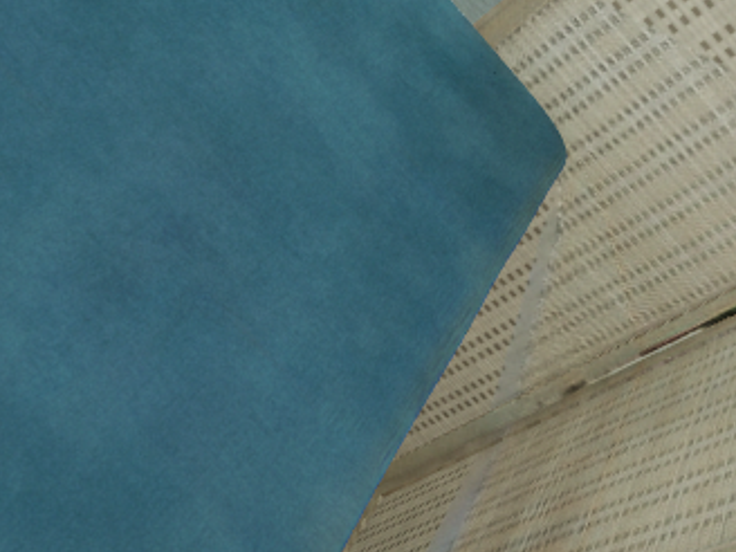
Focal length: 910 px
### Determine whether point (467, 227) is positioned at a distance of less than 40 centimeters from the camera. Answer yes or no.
No

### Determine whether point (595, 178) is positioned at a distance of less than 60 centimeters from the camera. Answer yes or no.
No

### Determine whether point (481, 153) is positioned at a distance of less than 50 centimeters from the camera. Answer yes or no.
No

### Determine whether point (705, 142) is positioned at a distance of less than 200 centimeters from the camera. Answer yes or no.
Yes

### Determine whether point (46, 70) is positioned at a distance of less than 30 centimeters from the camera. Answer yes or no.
No

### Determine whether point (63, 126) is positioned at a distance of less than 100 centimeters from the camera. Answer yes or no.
Yes

